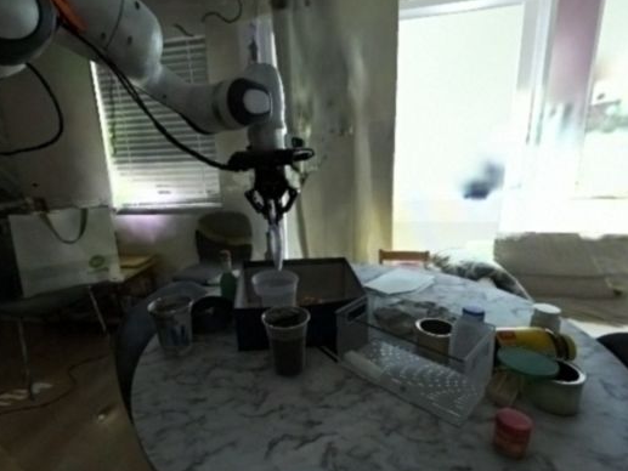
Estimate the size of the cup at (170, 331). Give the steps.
Actual size: about 14.1 cm
Edge pixels: (170, 296), (170, 357)
Size in the image = 357 - 296 = 61 px
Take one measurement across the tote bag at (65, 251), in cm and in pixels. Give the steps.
Actual size: about 46.1 cm
Edge pixels: (59, 210), (72, 289)
Size in the image = sqrt((72 - 59)^2 + (289 - 210)^2) = 80 px
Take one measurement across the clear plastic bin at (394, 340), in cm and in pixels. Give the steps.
Actual size: about 19.4 cm
Edge pixels: (397, 397), (425, 304)
Size in the image = sqrt((425 - 397)^2 + (397 - 304)^2) = 97 px
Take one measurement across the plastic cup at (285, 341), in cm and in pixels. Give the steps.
Actual size: about 14.2 cm
Edge pixels: (285, 306), (285, 377)
Size in the image = 377 - 306 = 71 px
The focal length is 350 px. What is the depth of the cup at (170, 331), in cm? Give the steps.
Distance = focal length * actual size / size in the image = 350 * 14.1 / 61 = 80.9 cm
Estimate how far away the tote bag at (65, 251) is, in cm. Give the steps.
Distance = focal length * actual size / size in the image = 350 * 46.1 / 80 = 201.7 cm
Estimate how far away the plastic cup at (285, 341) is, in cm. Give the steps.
Distance = focal length * actual size / size in the image = 350 * 14.2 / 71 = 70.0 cm
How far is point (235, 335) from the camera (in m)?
0.88
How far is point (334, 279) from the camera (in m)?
1.05
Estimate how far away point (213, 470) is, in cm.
51.0
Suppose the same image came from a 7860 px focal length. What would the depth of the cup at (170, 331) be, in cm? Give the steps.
Distance = focal length * actual size / size in the image = 7860 * 14.1 / 61 = 1816.8 cm
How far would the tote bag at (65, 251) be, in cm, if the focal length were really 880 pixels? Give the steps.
Distance = focal length * actual size / size in the image = 880 * 46.1 / 80 = 507.1 cm
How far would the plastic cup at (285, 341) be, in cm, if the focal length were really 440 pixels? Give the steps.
Distance = focal length * actual size / size in the image = 440 * 14.2 / 71 = 88.0 cm
